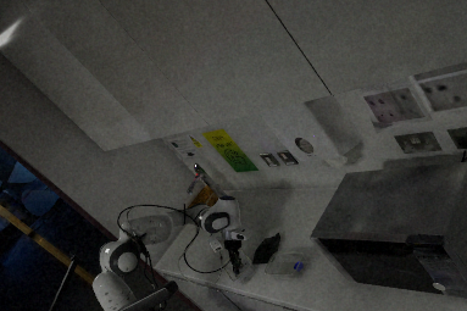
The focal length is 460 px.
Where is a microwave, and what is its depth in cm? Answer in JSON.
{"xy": [396, 238], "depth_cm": 121.0}
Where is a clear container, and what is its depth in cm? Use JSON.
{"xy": [282, 260], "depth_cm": 187.6}
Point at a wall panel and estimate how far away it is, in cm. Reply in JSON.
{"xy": [221, 12], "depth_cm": 113.7}
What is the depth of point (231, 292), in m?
2.072
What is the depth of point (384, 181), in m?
1.417
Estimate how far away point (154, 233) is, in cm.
168.2
